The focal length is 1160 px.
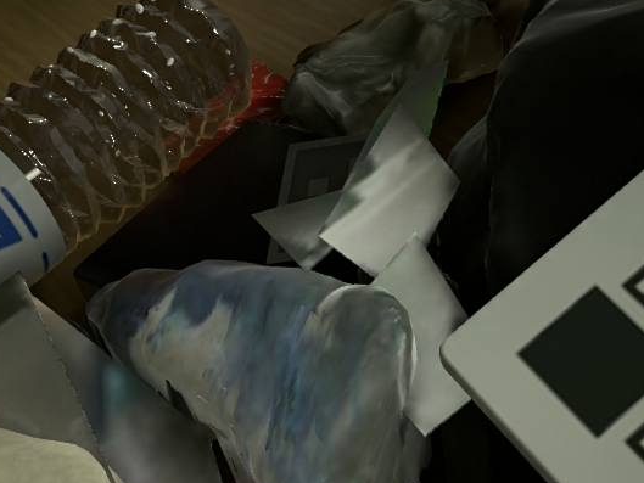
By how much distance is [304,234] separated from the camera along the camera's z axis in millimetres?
331

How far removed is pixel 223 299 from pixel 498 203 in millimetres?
77

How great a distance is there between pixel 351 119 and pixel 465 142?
0.083m

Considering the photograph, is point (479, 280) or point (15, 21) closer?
point (479, 280)

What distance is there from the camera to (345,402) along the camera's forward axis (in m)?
0.235

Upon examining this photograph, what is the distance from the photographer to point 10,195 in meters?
0.377

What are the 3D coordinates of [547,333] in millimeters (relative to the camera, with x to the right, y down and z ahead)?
(41, 17, 211)

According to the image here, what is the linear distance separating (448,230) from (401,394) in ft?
0.262

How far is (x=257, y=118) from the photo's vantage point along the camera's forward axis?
46.4 cm

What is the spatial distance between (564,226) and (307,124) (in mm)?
185

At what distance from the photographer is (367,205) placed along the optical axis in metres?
0.317

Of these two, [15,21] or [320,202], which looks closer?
[320,202]

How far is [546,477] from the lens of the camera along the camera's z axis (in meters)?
0.200

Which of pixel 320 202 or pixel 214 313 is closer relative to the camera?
pixel 214 313

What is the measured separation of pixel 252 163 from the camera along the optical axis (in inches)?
16.48

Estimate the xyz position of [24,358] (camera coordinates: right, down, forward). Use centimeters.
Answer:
(-8.5, 3.4, 33.4)

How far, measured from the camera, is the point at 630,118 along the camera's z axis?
26.7 cm
